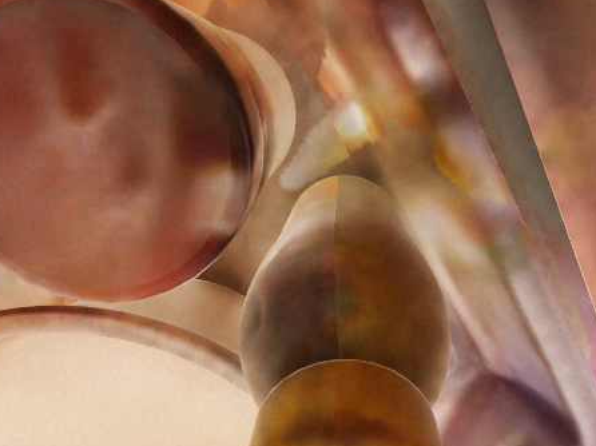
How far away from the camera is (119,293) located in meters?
0.111

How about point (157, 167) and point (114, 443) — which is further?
point (114, 443)

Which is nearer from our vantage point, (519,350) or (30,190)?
(30,190)

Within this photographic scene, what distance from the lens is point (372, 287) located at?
0.103m

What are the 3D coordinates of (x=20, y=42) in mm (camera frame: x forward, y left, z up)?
(99, 49, 32)

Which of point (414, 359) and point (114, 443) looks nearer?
point (414, 359)

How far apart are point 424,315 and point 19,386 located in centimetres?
15.0

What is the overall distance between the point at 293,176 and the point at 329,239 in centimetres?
10.0

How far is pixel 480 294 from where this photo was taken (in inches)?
7.49

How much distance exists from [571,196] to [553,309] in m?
0.082

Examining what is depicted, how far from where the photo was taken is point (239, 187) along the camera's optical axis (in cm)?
10.3

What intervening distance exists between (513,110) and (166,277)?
15.8 cm

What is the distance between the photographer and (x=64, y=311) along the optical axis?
0.455 ft

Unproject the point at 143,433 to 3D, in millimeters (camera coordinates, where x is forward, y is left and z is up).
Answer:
(186, 54, -74)

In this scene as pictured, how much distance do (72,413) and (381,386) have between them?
14.7cm

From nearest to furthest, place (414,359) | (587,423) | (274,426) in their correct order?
(274,426) < (414,359) < (587,423)

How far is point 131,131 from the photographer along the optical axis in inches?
3.99

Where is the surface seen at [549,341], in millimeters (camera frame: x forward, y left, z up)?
(169, -86, -40)

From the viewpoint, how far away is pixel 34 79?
0.100m

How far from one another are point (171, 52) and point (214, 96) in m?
0.010

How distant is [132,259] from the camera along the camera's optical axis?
108mm

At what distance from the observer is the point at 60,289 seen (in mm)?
111

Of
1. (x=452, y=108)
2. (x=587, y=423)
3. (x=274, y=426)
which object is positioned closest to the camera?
(x=274, y=426)
